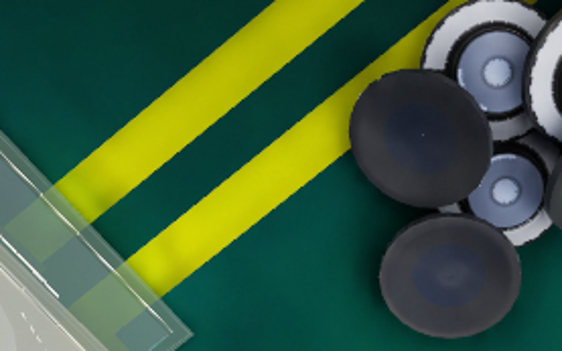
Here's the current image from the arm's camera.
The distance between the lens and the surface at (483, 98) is 24 cm.
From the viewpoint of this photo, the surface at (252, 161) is 26 cm away.
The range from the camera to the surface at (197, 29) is 25 cm.
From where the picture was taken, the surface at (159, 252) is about 27 cm away.
